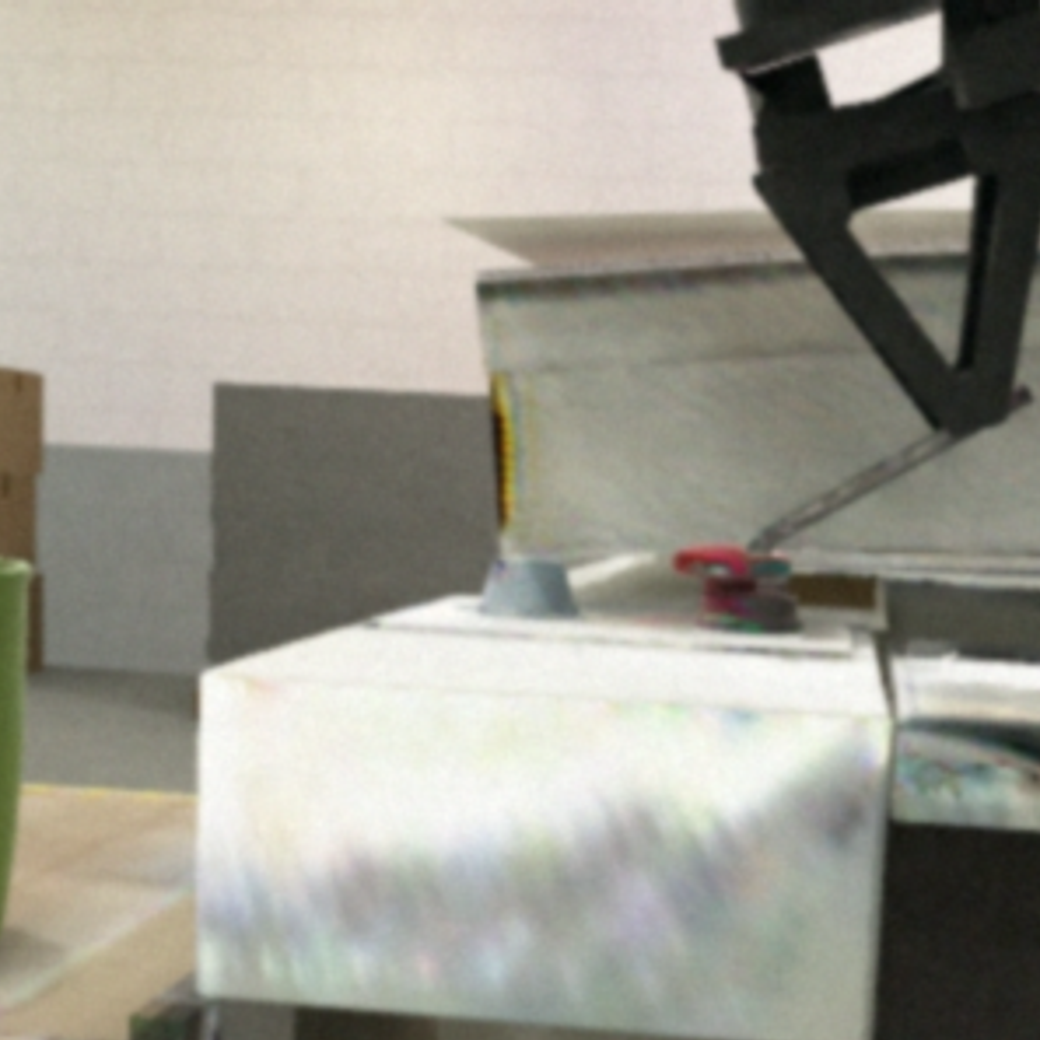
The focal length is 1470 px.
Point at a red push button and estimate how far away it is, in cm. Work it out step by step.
Location: (716, 558)
Edge pixels: (672, 567), (790, 567)
Apparent span = 790 - 672 = 118 px
Real span: about 3.6 cm
Distance = focal length * real span / apparent span = 1470 * 3.6 / 118 = 44.8 cm
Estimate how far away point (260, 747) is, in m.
0.317
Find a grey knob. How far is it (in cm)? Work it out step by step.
Location: (527, 600)
Edge pixels: (483, 588), (570, 588)
Apparent span = 570 - 483 = 87 px
Real span: about 2.7 cm
Distance = focal length * real span / apparent span = 1470 * 2.7 / 87 = 45.6 cm
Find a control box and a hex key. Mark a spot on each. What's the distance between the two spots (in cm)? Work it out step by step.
Control box: pixel (376, 800), depth: about 31.6 cm
Hex key: pixel (859, 488), depth: about 36.9 cm
Gap across the image: about 13.0 cm
Depth gap = 36.9 - 31.6 = 5.3 cm
Total distance = sqrt(gap across the image^2 + depth gap^2) = sqrt(13.0^2 + 5.3^2) = 14.0 cm
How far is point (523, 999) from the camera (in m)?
0.318
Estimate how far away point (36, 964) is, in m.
0.382
